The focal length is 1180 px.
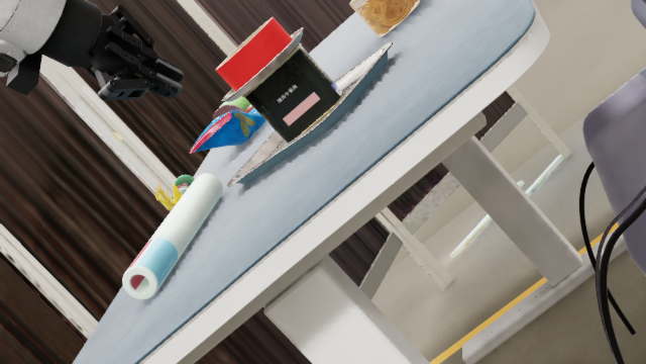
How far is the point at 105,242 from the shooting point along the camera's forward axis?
8.094ft

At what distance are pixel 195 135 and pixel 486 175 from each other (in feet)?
2.295

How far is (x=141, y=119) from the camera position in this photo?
2.608 metres

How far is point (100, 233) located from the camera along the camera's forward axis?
246.8 centimetres

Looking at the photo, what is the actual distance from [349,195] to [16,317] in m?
0.856

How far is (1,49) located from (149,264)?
0.306 meters

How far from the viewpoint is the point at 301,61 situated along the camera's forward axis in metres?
1.497

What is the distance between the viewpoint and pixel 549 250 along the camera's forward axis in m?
2.424

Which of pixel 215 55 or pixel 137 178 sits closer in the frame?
pixel 137 178

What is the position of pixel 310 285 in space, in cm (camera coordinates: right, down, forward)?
(-1.3, 10.5, 119.4)

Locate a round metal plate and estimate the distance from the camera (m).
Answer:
(235, 95), 1.479 m

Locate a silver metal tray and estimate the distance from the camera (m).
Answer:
(249,172), 1.505 m

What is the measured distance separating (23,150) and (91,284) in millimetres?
310

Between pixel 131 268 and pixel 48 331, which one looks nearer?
pixel 131 268

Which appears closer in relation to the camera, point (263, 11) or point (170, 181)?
point (170, 181)

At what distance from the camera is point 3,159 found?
2406mm

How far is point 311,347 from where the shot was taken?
121.5cm

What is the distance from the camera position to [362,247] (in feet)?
9.562

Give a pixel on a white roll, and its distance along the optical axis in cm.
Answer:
(148, 269), 138.8 cm

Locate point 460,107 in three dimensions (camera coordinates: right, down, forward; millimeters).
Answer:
(123, -66, 1053)

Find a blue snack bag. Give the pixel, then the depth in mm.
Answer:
(234, 131), 1949 mm
